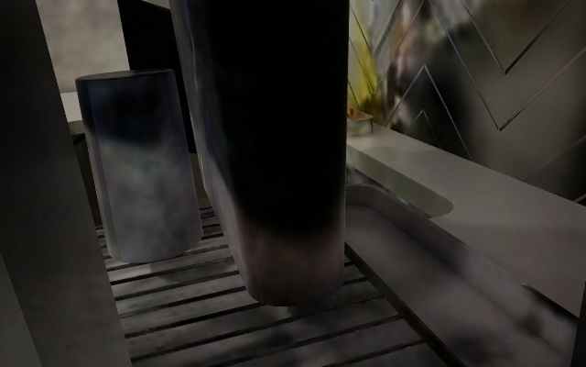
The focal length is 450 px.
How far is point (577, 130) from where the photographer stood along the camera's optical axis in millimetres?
406

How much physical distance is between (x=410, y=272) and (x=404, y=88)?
43.6cm

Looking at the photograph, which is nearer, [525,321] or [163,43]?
[525,321]

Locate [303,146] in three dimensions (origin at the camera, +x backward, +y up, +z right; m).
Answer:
(-0.195, 0.016, 0.005)

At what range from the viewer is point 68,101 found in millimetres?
1286

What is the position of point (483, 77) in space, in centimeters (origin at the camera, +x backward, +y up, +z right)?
(-50.8, 11.9, 21.4)

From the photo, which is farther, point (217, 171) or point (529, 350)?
point (217, 171)

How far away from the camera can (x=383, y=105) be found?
740 mm

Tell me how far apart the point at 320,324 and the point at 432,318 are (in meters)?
0.061

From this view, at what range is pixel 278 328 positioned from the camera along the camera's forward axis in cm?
24.8

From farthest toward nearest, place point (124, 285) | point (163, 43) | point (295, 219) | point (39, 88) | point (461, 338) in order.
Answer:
point (163, 43), point (124, 285), point (461, 338), point (295, 219), point (39, 88)

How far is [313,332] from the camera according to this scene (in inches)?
9.55

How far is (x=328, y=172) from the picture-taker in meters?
0.205

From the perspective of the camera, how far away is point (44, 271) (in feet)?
0.197

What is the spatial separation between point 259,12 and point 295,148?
0.185 feet

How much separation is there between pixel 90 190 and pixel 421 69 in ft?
2.601

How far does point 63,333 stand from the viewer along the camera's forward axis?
0.064 meters

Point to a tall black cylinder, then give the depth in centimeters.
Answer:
(249,94), 18.4 centimeters
